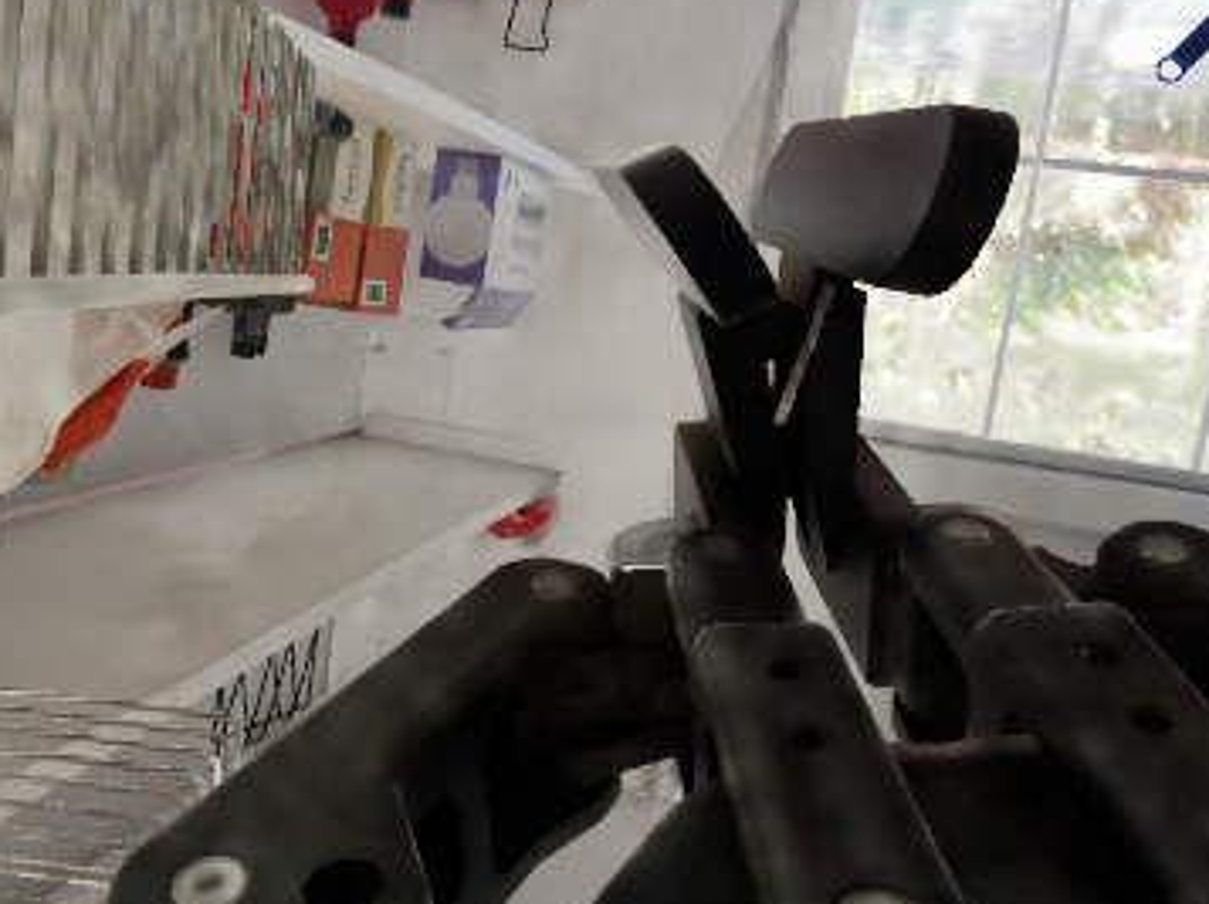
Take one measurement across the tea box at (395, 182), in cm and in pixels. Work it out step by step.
Real span: about 8.0 cm
Opposite edges: (390, 226), (402, 138)
Span in pixels = sqrt((402 - 390)^2 + (226 - 138)^2) = 89 px
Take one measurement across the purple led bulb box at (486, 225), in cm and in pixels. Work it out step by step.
Real span: about 18.0 cm
Opposite edges: (472, 327), (496, 156)
Span in pixels = sqrt((496 - 472)^2 + (327 - 156)^2) = 173 px
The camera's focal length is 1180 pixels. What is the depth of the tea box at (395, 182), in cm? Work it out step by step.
Depth = focal length * real span / span in pixels = 1180 * 8.0 / 89 = 106.1 cm
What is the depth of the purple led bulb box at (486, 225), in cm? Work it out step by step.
Depth = focal length * real span / span in pixels = 1180 * 18.0 / 173 = 122.8 cm
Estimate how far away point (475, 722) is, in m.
0.105
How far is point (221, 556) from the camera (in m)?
0.946
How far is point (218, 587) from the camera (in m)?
0.869
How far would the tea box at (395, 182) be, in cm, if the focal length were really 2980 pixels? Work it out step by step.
Depth = focal length * real span / span in pixels = 2980 * 8.0 / 89 = 267.9 cm
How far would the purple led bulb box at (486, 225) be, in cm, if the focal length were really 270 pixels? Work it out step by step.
Depth = focal length * real span / span in pixels = 270 * 18.0 / 173 = 28.1 cm
